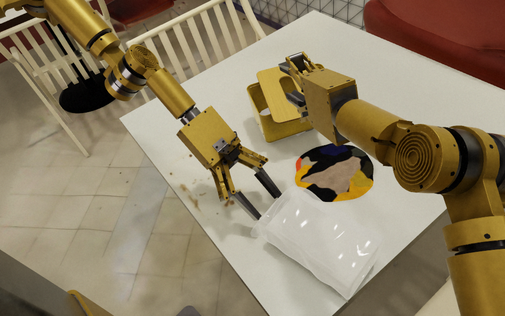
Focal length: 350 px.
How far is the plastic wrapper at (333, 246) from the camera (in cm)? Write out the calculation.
Physical size ≈ 20.3 cm
Edge pixels: (271, 204), (368, 271)
Apparent size = √((368 - 271)² + (271 - 204)²) = 118 px
Distance from the camera = focal length × physical size / apparent size = 350 × 20.3 / 118 = 60.2 cm
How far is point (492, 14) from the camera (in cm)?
82.4
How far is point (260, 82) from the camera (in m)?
0.88
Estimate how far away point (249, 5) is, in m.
1.40
